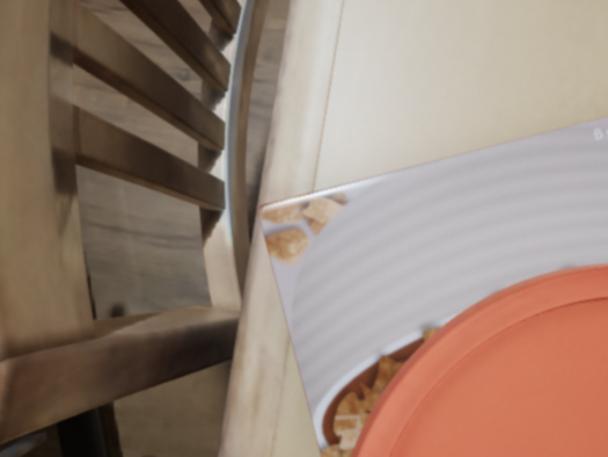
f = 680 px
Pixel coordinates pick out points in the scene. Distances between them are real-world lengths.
The direct distance between point 477,128 and point 178,100 works out to 19.8 cm.
For point 151,263 versus point 178,100, the deeper object is point 151,263.
Point 525,40 lies at roughly 32.5 cm from the camera.
In camera coordinates, point 477,128 has a depth of 32.3 cm.
Point 540,14 is at a depth of 32.5 cm.
